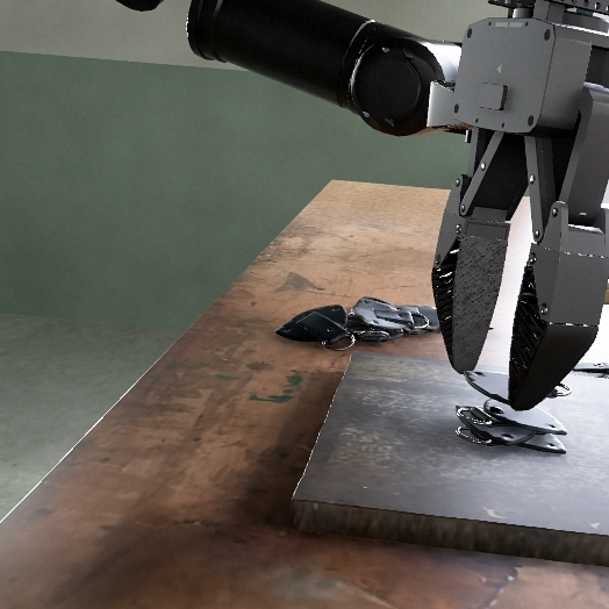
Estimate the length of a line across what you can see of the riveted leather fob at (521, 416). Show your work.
Real span ≈ 5.0 cm
Endpoints: (458, 409), (557, 420)
Span in the image = √((557 - 458)² + (420 - 409)²) = 100 px
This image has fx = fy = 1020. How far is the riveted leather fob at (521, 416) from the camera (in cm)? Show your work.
Depth = focal length · real span / span in the image = 1020 · 5.0 / 100 = 51.0 cm
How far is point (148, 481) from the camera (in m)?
0.459
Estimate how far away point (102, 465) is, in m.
0.473
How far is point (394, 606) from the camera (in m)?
0.372
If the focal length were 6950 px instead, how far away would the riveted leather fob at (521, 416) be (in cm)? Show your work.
Depth = focal length · real span / span in the image = 6950 · 5.0 / 100 = 347.5 cm
